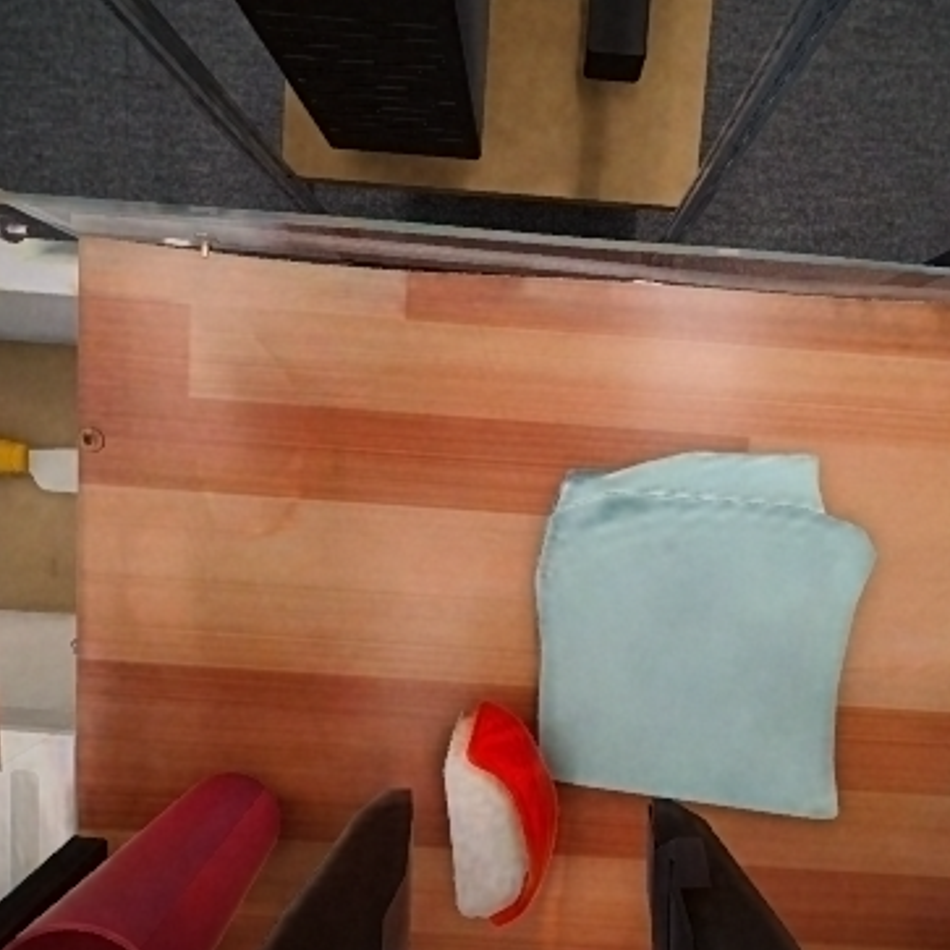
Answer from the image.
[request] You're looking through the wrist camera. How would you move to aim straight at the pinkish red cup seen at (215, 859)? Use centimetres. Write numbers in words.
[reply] Left: nine centimetres / down: two centimetres.
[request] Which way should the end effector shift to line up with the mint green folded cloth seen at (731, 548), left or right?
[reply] Right.
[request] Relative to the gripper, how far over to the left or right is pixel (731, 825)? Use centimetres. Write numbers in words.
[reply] Right: seven centimetres.
